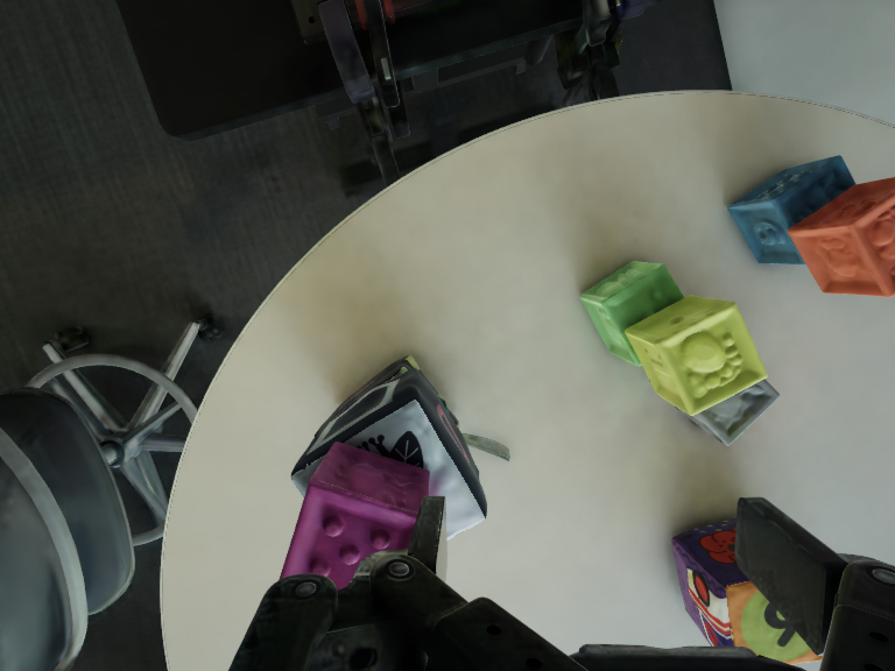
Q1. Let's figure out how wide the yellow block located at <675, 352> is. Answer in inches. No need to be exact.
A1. Approximately 3 inches.

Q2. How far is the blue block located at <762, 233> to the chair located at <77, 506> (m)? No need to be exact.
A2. Approximately 1.15 metres.

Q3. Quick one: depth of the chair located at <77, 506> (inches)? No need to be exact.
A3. Approximately 37 inches.

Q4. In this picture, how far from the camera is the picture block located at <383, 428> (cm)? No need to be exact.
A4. Approximately 26 centimetres.

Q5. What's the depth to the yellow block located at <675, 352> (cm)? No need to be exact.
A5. Approximately 31 centimetres.

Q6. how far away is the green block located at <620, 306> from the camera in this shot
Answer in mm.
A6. Approximately 362 millimetres.

